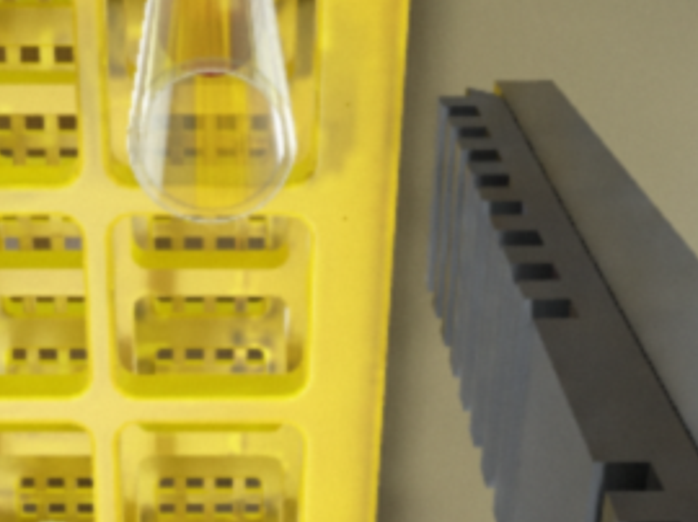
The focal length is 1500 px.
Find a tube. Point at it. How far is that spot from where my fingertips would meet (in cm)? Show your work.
Where the fingertips would meet: pixel (207, 182), depth ≈ 9.6 cm
Tube: pixel (210, 83), depth ≈ 14.1 cm
Forward = object depth - fingertip depth = 14.1 - 9.6 = 4.5 cm
Right of the fingertips ≈ 0.1 cm
Down from the fingertips ≈ -1.7 cm
Total distance = √(forward² + right² + down²) = √(4.5² + 0.1² + (-1.7)²) = 4.8 cm
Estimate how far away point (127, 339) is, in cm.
16.7
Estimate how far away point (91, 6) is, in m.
0.12
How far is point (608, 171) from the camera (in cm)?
7.8
